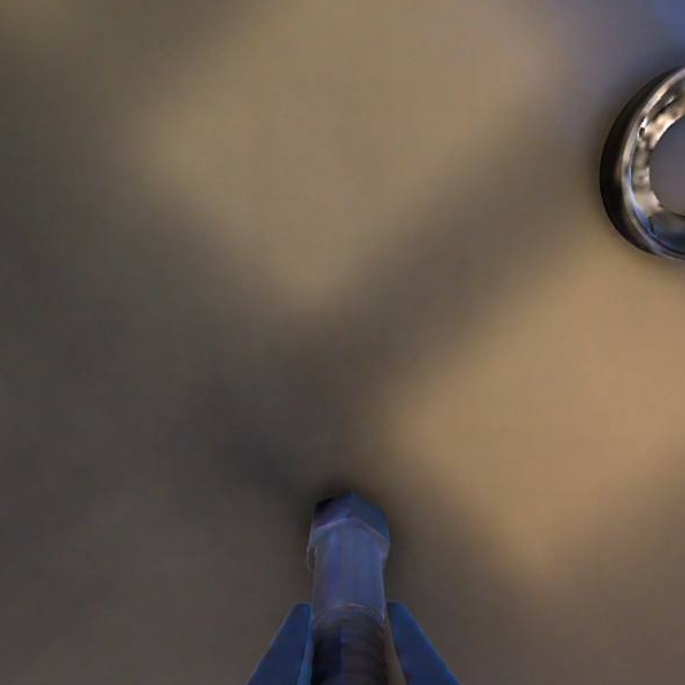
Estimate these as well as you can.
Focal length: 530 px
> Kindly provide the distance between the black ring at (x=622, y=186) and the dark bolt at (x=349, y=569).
Just about 93 millimetres.
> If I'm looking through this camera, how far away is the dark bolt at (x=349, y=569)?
Looks like 108 millimetres.
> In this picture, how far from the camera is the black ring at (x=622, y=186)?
It's roughly 103 millimetres from the lens.
